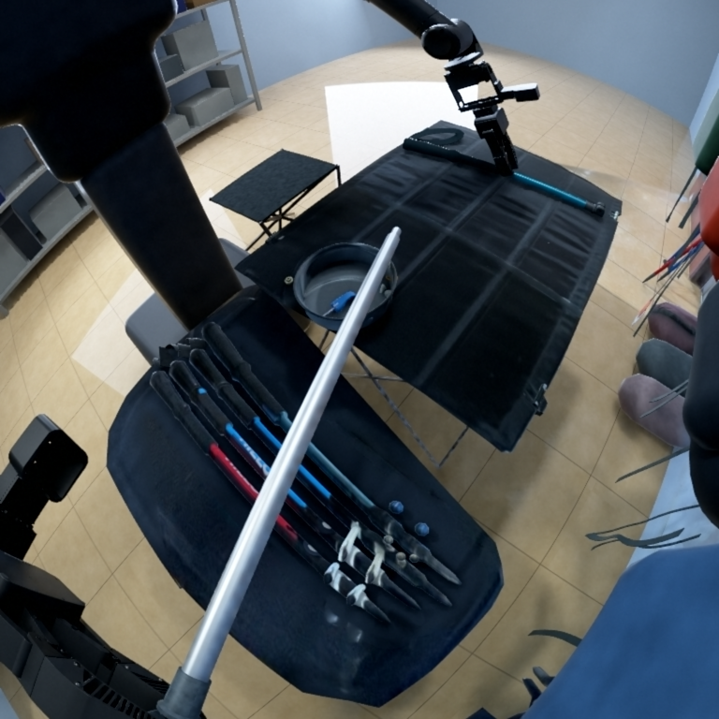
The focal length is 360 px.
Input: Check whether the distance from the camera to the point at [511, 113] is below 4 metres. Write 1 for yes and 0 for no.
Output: 1
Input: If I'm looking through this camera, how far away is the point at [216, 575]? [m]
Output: Roughly 0.461 metres
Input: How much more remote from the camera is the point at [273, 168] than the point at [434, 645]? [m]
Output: Roughly 0.716 metres
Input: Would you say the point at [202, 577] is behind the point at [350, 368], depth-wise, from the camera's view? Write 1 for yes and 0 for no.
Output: 0
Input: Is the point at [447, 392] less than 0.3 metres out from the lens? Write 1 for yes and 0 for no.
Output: 0
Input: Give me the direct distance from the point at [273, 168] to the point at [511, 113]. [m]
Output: Roughly 1.910 metres
